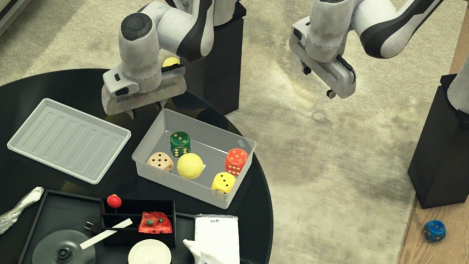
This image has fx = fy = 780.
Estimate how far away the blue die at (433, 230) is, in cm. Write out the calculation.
True size ≈ 6.5 cm
Edge pixels: (424, 233), (445, 228)
Size in pixels = √((445 - 424)² + (233 - 228)²) = 22 px
Distance = focal length × true size / size in pixels = 780 × 6.5 / 22 = 230.5 cm
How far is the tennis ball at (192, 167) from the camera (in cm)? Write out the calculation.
True size ≈ 6.2 cm
Edge pixels: (178, 160), (201, 172)
Size in pixels = √((201 - 178)² + (172 - 160)²) = 26 px
Distance = focal length × true size / size in pixels = 780 × 6.2 / 26 = 186.0 cm
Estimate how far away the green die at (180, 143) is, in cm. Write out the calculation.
True size ≈ 5.0 cm
Edge pixels: (170, 145), (190, 143)
Size in pixels = √((190 - 170)² + (145 - 143)²) = 20 px
Distance = focal length × true size / size in pixels = 780 × 5.0 / 20 = 195.0 cm
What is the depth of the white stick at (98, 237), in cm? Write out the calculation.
True size ≈ 8.0 cm
Edge pixels: (81, 247), (112, 230)
Size in pixels = √((112 - 81)² + (247 - 230)²) = 35 px
Distance = focal length × true size / size in pixels = 780 × 8.0 / 35 = 178.3 cm
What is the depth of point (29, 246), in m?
1.808
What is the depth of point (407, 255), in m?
2.315
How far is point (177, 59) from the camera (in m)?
2.676
